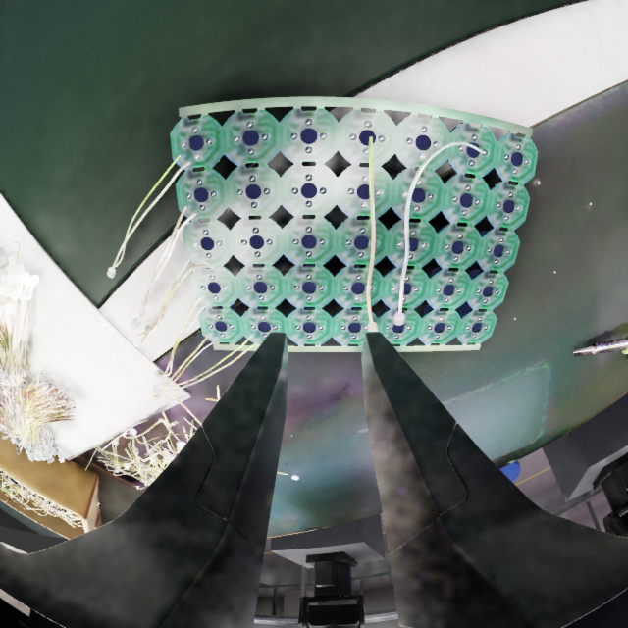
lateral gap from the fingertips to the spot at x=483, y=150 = Right by 55 mm.
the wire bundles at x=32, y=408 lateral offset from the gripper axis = Left by 210 mm.
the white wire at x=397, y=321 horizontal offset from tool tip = Right by 30 mm.
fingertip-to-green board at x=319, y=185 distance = 53 mm.
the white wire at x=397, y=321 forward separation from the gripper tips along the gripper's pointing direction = 34 mm.
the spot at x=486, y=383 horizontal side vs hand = Right.
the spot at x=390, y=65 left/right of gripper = Right.
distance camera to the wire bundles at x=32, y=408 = 169 mm.
